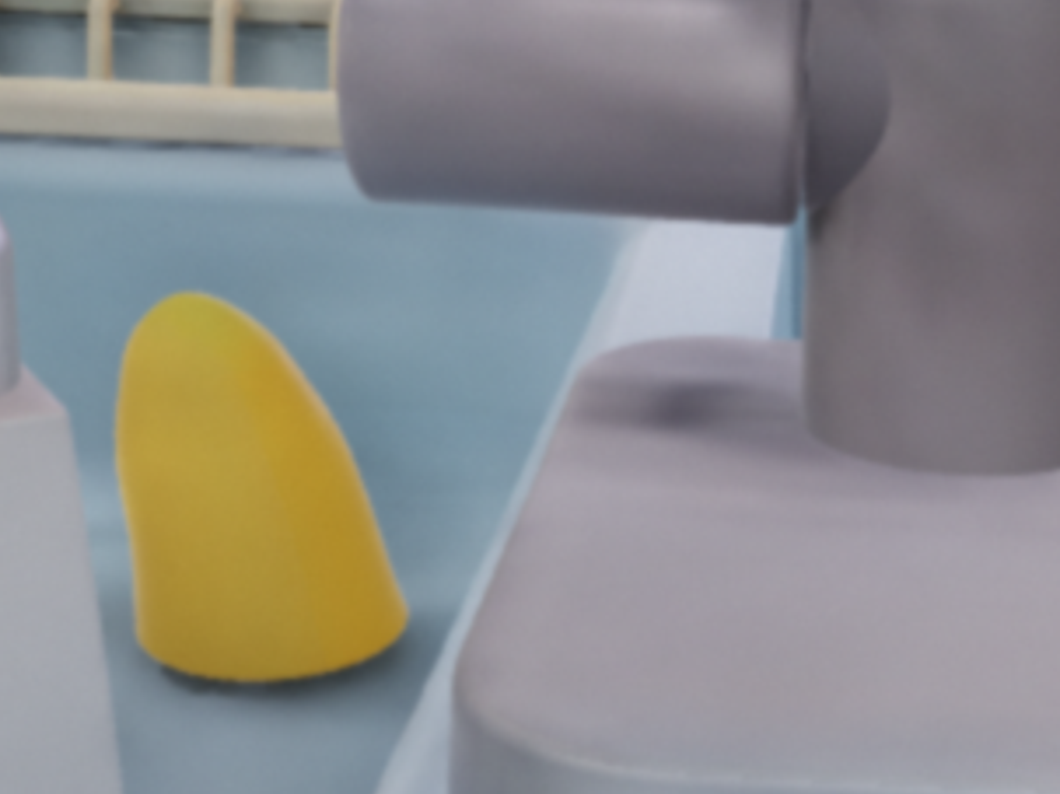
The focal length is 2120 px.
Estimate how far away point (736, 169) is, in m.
0.167
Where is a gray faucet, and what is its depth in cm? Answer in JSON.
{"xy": [592, 71], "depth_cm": 16.4}
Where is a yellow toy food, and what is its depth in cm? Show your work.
Position in the image: (225, 512)
Edges: (232, 304), (279, 677)
Size in the image = √((279 − 232)² + (677 − 304)²) = 376 px
True size ≈ 4.8 cm
Distance from the camera = focal length × true size / size in the image = 2120 × 4.8 / 376 = 27.1 cm
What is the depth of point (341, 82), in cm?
16.5
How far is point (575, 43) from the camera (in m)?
0.164
